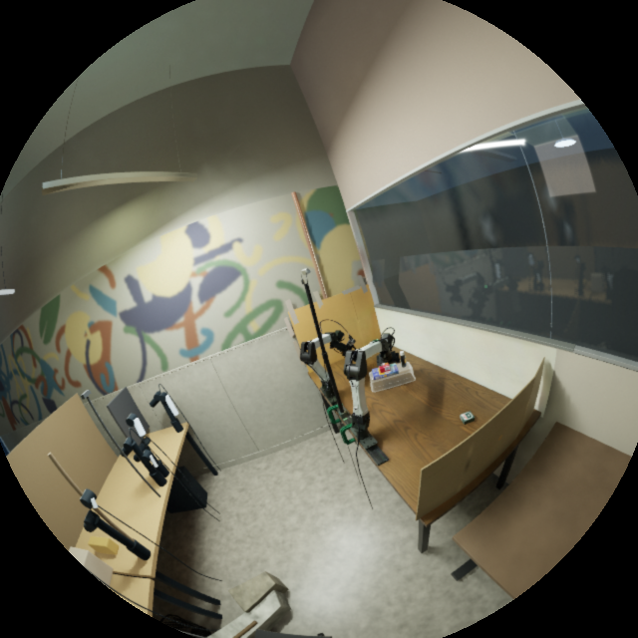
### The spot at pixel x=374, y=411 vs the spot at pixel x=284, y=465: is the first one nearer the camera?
Yes

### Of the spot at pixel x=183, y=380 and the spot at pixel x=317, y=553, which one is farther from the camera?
The spot at pixel x=183, y=380

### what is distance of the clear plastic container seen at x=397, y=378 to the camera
1.49 m

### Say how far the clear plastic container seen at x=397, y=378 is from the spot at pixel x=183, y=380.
1.76 m

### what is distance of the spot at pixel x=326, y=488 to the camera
1.57 m

